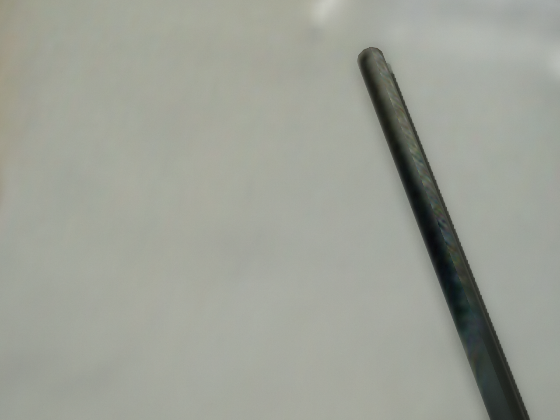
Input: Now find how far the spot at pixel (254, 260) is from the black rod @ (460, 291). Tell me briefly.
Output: They're about 6.4 cm apart.
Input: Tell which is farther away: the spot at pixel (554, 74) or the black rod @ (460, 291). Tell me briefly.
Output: It's the spot at pixel (554, 74).
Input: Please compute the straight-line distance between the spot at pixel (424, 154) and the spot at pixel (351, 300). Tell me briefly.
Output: That's roughly 7.0 cm.
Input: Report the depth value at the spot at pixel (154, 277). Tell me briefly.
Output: About 57.5 cm from the camera.
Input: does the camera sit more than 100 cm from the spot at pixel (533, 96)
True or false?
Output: false
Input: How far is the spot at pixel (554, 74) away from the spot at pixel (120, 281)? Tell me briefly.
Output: 16.3 cm
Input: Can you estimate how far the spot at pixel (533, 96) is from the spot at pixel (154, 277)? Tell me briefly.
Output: 14.1 cm or so.
